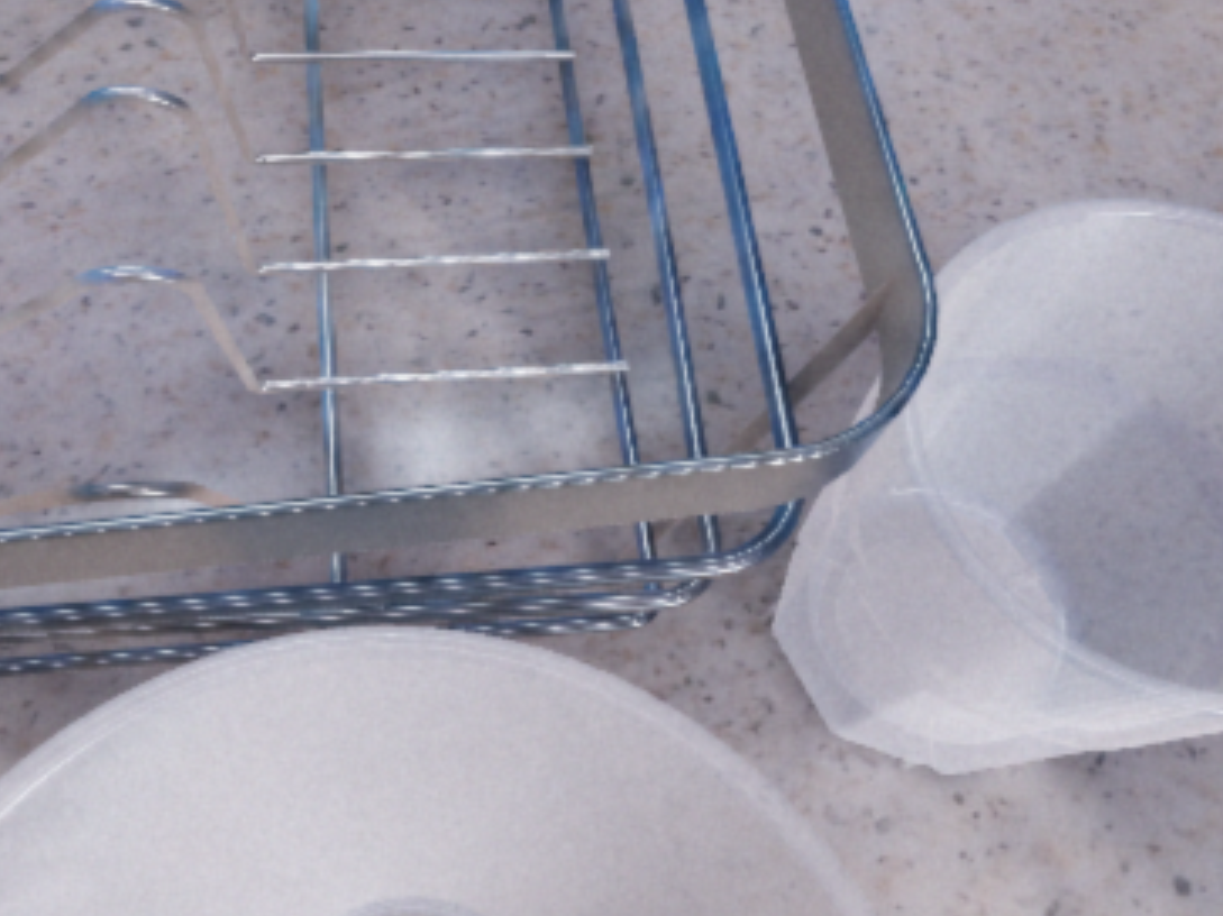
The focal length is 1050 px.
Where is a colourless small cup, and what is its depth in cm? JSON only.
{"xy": [1153, 476], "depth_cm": 20.0}
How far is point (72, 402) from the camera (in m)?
0.250
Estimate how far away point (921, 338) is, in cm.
12.8
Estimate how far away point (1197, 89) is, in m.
0.295
